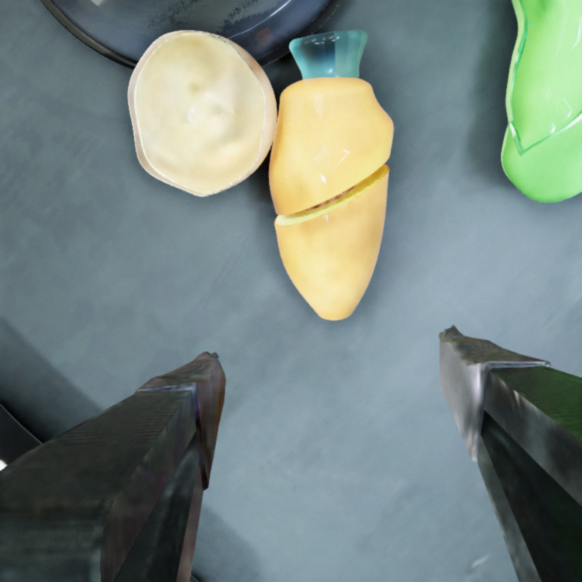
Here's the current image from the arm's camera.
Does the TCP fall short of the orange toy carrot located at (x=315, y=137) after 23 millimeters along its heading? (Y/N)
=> Y
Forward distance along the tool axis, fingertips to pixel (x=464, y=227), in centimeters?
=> Something like 6.3 centimeters.
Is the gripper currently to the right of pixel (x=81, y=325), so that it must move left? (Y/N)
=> Y
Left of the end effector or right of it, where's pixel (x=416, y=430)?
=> Confirmed: right.
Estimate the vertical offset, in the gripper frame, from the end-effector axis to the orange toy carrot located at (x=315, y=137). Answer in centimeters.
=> You'd move 4.0 centimeters up.
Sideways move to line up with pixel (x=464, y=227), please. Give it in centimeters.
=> Around 5.0 centimeters right.
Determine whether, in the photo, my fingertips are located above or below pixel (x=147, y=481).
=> In the photo, the fingertips are above pixel (x=147, y=481).
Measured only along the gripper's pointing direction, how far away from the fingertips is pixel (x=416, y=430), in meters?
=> About 0.039 meters, forward only.
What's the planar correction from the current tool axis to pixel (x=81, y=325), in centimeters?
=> Go 8.0 centimeters left and 3.0 centimeters down.
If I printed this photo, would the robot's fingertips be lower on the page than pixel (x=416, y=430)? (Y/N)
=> N.
